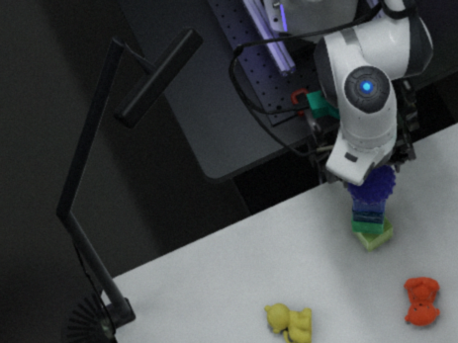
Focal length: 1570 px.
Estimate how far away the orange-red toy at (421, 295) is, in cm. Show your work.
Actual size ≈ 8.7 cm
Endpoints: (421, 276), (421, 325)
Size in the image = 325 − 276 = 49 px
Distance = focal length × actual size ÷ size in the image = 1570 × 8.7 ÷ 49 = 278.8 cm
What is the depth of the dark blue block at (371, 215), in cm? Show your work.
Actual size ≈ 5.5 cm
Endpoints: (352, 213), (383, 217)
Size in the image = √((383 − 352)² + (217 − 213)²) = 31 px
Distance = focal length × actual size ÷ size in the image = 1570 × 5.5 ÷ 31 = 278.5 cm
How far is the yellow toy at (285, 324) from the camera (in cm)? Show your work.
Actual size ≈ 7.7 cm
Endpoints: (269, 324), (312, 324)
Size in the image = 312 − 269 = 43 px
Distance = focal length × actual size ÷ size in the image = 1570 × 7.7 ÷ 43 = 281.1 cm
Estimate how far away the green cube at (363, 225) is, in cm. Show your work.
Actual size ≈ 5.7 cm
Endpoints: (352, 224), (383, 229)
Size in the image = √((383 − 352)² + (229 − 224)²) = 31 px
Distance = focal length × actual size ÷ size in the image = 1570 × 5.7 ÷ 31 = 288.7 cm
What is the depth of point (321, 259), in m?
2.870
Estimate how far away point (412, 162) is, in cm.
293.3
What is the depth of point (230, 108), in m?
2.869
